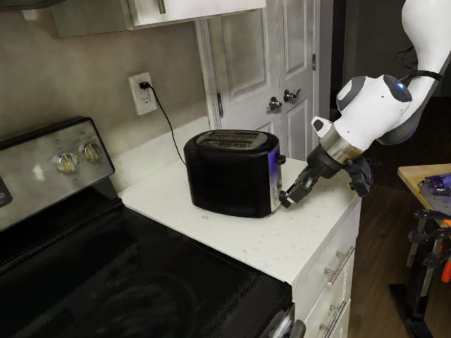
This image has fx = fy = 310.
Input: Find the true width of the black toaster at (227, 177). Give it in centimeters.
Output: 24.1
